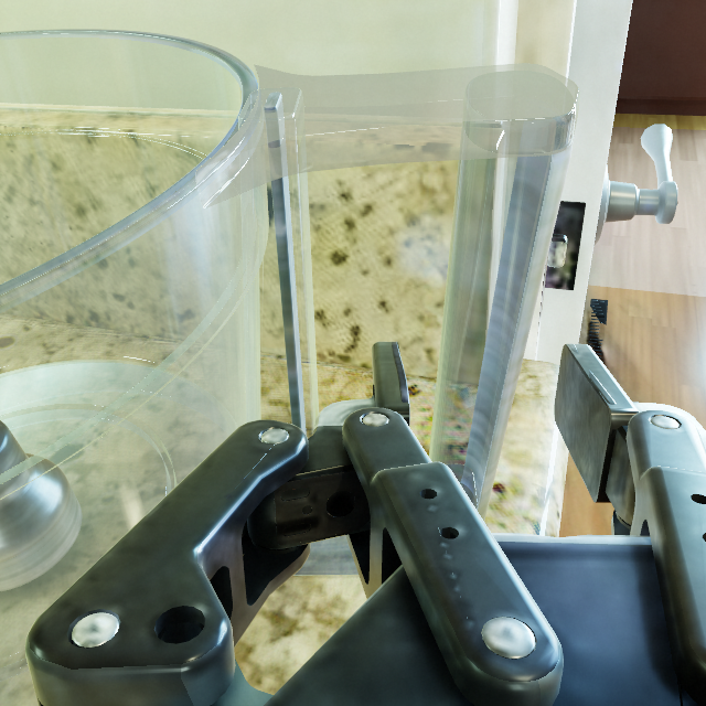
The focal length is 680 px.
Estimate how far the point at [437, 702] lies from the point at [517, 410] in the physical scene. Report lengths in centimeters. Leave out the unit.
20.1
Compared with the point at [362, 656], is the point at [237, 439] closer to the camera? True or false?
false
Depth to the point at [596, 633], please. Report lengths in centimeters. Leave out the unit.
8.3
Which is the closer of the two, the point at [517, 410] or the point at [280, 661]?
point at [280, 661]
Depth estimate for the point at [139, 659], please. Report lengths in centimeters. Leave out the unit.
7.7
